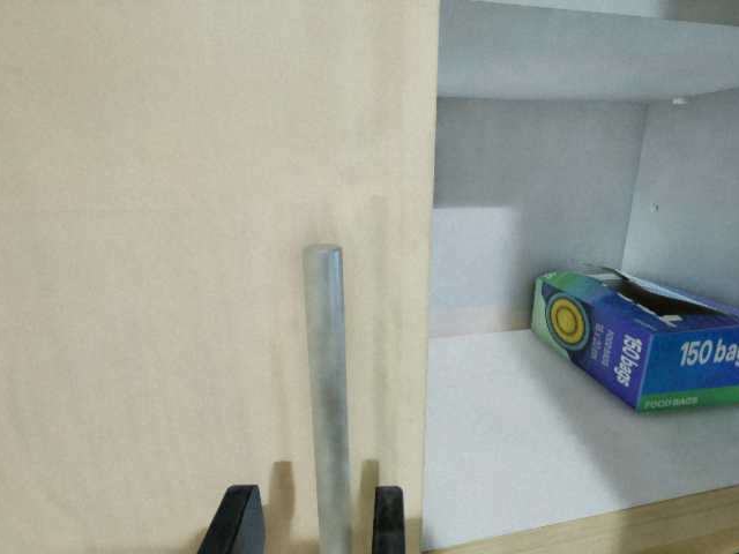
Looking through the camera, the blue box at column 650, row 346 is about 0.313 m away.
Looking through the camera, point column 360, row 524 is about 0.175 m away.
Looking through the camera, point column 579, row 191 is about 0.472 m away.
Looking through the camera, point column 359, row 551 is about 0.180 m away.
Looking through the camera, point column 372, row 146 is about 0.132 m away.
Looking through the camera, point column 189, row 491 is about 0.155 m away.
